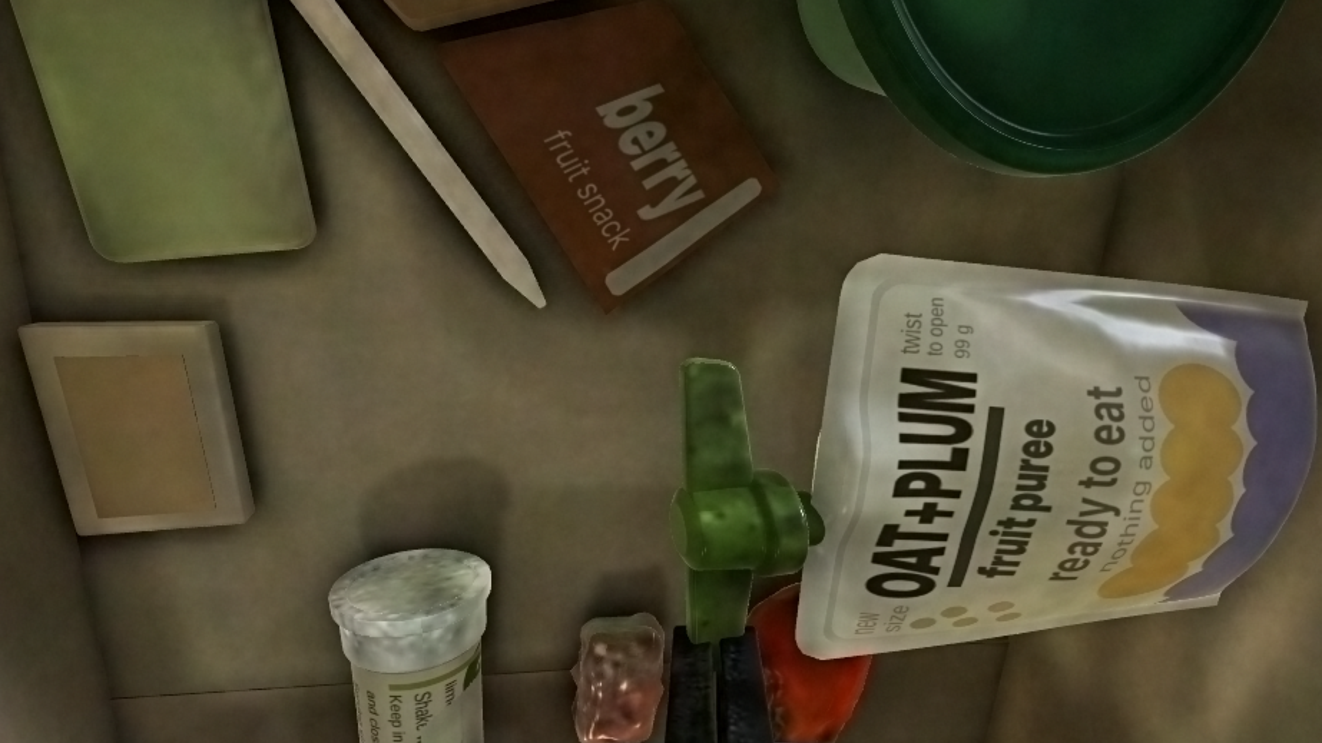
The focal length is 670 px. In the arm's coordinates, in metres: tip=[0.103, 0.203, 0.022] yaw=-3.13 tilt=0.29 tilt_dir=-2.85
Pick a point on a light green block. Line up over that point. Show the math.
Light green block: at (198, 82)
Where the gripper would land: (642, 529)
Offset right in the picture: about -0.082 m
Offset up in the picture: about 0.104 m
Picture right, in the arm's axes = (cos(yaw), sin(yaw)) = (cos(-3.13), sin(-3.13)) = (-1.000, -0.012)
Picture up, in the arm's axes = (-sin(yaw), cos(yaw)) = (0.012, -1.000)
Move = offset right * picture right + offset up * picture up = -0.082 * (-1.000, -0.012) + 0.104 * (0.012, -1.000) = (0.083, -0.103) m
Goal = tip + move = (0.103, 0.203) + (0.083, -0.103) = (0.186, 0.100) m
Length of the move = sqrt(0.083^2 + (-0.103)^2) = 0.132 m
Already lined up (within 0.02 m)? 0.132 >= 0.02, so no
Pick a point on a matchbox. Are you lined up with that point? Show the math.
Matchbox: at (162, 420)
Where the gripper would land: (642, 529)
Offset right in the picture: about -0.103 m
Offset up in the picture: about 0.041 m
Picture right, in the arm's axes = (cos(yaw), sin(yaw)) = (cos(-3.13), sin(-3.13)) = (-1.000, -0.012)
Picture up, in the arm's axes = (-sin(yaw), cos(yaw)) = (0.012, -1.000)
Move = offset right * picture right + offset up * picture up = -0.103 * (-1.000, -0.012) + 0.041 * (0.012, -1.000) = (0.103, -0.040) m
Goal = tip + move = (0.103, 0.203) + (0.103, -0.040) = (0.206, 0.163) m
Length of the move = sqrt(0.103^2 + (-0.040)^2) = 0.110 m
Lined up (within 0.02 m)? 0.110 >= 0.02, so no
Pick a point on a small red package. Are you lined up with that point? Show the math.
Small red package: at (638, 159)
Where the gripper would land: (642, 529)
Offset right in the picture: about 0.000 m
Offset up in the picture: about 0.093 m
Picture right, in the arm's axes = (cos(yaw), sin(yaw)) = (cos(-3.13), sin(-3.13)) = (-1.000, -0.012)
Picture up, in the arm's axes = (-sin(yaw), cos(yaw)) = (0.012, -1.000)
Move = offset right * picture right + offset up * picture up = 0.000 * (-1.000, -0.012) + 0.093 * (0.012, -1.000) = (0.001, -0.093) m
Goal = tip + move = (0.103, 0.203) + (0.001, -0.093) = (0.104, 0.110) m
Length of the move = sqrt(0.001^2 + (-0.093)^2) = 0.093 m
Lined up (within 0.02 m)? 0.093 >= 0.02, so no
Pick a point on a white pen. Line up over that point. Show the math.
White pen: at (368, 83)
Where the gripper would land: (642, 529)
Offset right in the picture: about -0.054 m
Offset up in the picture: about 0.105 m
Picture right, in the arm's axes = (cos(yaw), sin(yaw)) = (cos(-3.13), sin(-3.13)) = (-1.000, -0.012)
Picture up, in the arm's axes = (-sin(yaw), cos(yaw)) = (0.012, -1.000)
Move = offset right * picture right + offset up * picture up = -0.054 * (-1.000, -0.012) + 0.105 * (0.012, -1.000) = (0.055, -0.104) m
Goal = tip + move = (0.103, 0.203) + (0.055, -0.104) = (0.158, 0.099) m
Length of the move = sqrt(0.055^2 + (-0.104)^2) = 0.118 m
Already lined up (within 0.02 m)? 0.118 >= 0.02, so no
